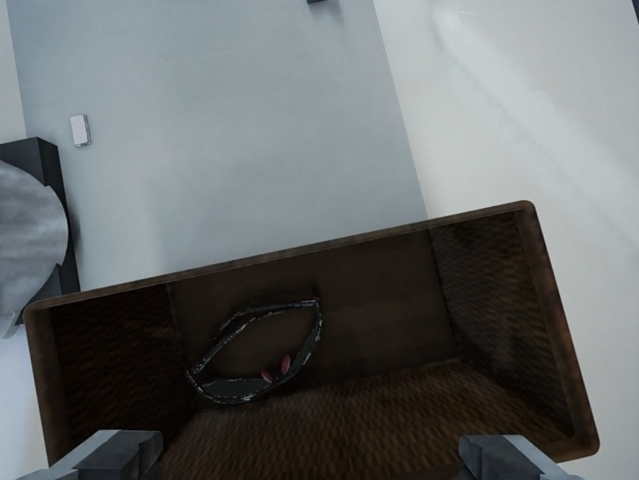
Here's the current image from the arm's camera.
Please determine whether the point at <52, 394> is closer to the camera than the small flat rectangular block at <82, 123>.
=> yes
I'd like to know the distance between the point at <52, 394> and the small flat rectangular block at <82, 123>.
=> approx. 27.4 cm
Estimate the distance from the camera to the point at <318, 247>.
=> approx. 15.3 cm
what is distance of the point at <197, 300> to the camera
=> approx. 29.6 cm
